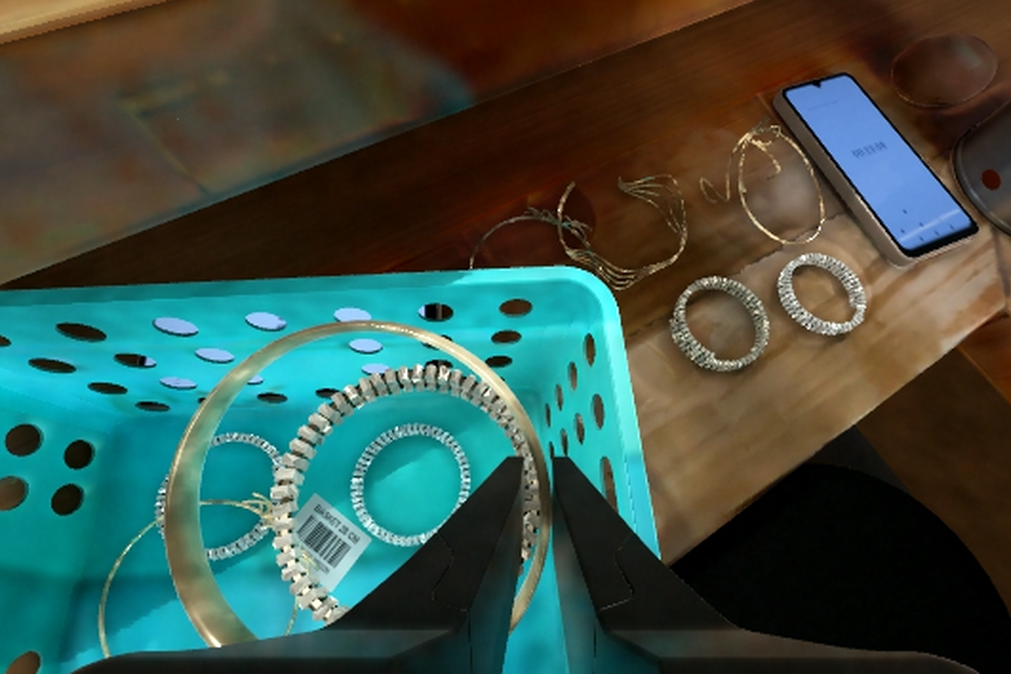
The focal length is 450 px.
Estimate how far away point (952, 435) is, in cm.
105.7
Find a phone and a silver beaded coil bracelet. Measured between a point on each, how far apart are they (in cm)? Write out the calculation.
Phone: at (867, 183), depth: about 36.1 cm
Silver beaded coil bracelet: at (680, 328), depth: about 29.9 cm
Offset across the image: about 20.4 cm
Depth offset = 36.1 - 29.9 = 6.2 cm
Total distance = sqrt(offset across the image^2 + depth offset^2) = sqrt(20.4^2 + 6.2^2) = 21.3 cm
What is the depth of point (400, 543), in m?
0.239
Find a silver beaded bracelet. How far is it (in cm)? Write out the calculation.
Pixel: (791, 303)
Edges: (795, 259), (848, 330)
Span in the image = sqrt((848 - 795)^2 + (330 - 259)^2) = 89 px
Physical span: about 6.1 cm
Depth = focal length * physical span / span in the image = 450 * 6.1 / 89 = 30.8 cm
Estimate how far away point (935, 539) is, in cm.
50.6
